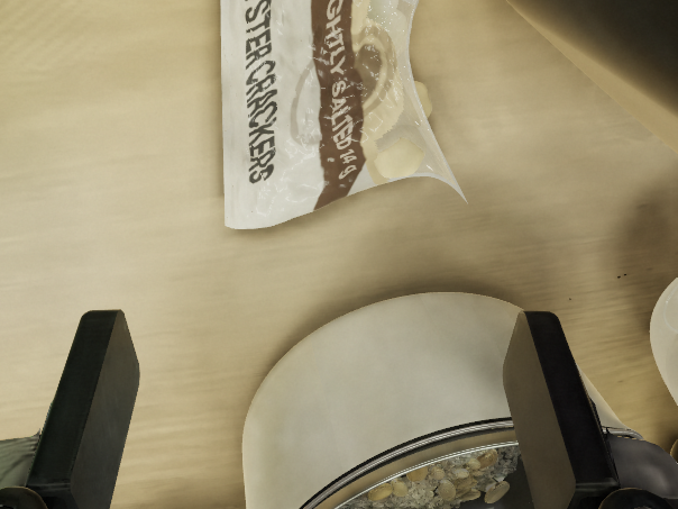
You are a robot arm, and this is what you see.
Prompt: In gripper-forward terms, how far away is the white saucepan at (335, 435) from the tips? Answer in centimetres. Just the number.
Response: 3.2

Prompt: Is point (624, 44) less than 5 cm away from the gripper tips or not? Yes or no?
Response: no

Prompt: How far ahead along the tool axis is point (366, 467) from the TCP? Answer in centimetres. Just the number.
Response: 1.6

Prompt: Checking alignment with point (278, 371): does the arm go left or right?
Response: left

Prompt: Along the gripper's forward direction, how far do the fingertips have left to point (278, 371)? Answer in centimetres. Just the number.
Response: 7.6

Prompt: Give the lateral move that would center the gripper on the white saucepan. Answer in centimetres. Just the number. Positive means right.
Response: 0.5

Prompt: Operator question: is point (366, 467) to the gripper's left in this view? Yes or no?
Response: no

